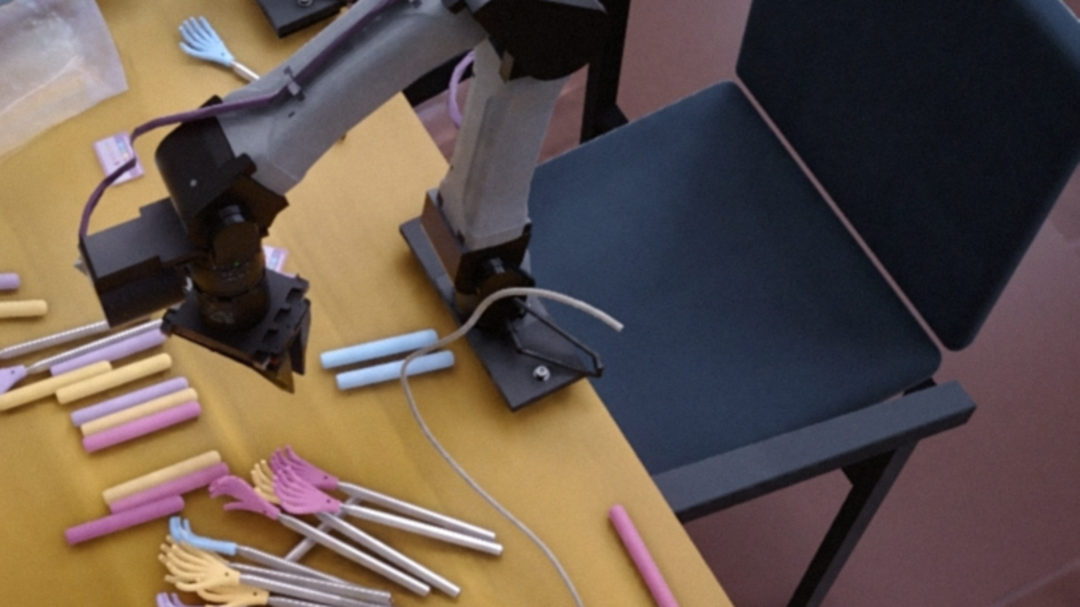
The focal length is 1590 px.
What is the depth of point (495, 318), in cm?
135.9
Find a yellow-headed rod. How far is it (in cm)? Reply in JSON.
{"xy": [215, 574], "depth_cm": 129.3}
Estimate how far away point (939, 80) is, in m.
1.50
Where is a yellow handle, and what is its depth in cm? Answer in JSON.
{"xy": [74, 394], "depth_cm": 138.1}
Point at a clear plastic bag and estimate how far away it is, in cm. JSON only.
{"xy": [66, 99], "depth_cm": 150.8}
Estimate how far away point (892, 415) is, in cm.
147.3
